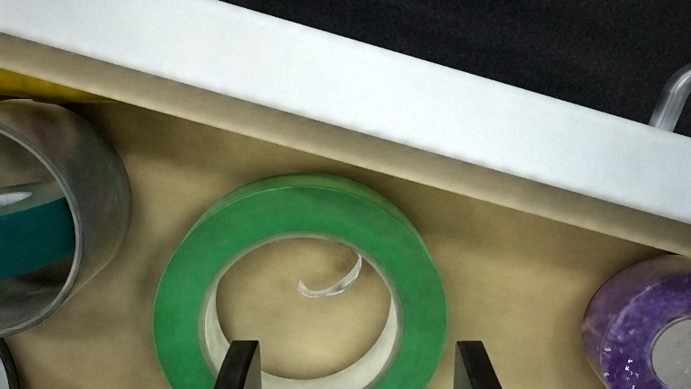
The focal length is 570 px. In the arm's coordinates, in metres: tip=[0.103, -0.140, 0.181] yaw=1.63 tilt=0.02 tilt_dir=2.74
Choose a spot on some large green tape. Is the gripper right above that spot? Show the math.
Large green tape: at (179, 321)
Spot straight below the gripper: (352, 255)
Offset right in the image ≈ -0.069 m
Offset up in the image ≈ -0.018 m
Image right, in the arm's axes = (cos(yaw), sin(yaw)) = (cos(1.63), sin(1.63)) = (-0.059, 0.998)
Image up, in the arm's axes = (-sin(yaw), cos(yaw)) = (-0.998, -0.059)
Move = offset right · image right + offset up · image up = -0.069 · (-0.059, 0.998) + (-0.018) · (-0.998, -0.059) = (0.022, -0.068) m
New position = tip + move = (0.103, -0.140) + (0.022, -0.068) = (0.125, -0.208) m
Distance to move = √(0.022² + (-0.068)²) = 0.071 m
Lined up (within 0.02 m)? 0.071 ≥ 0.02, so no
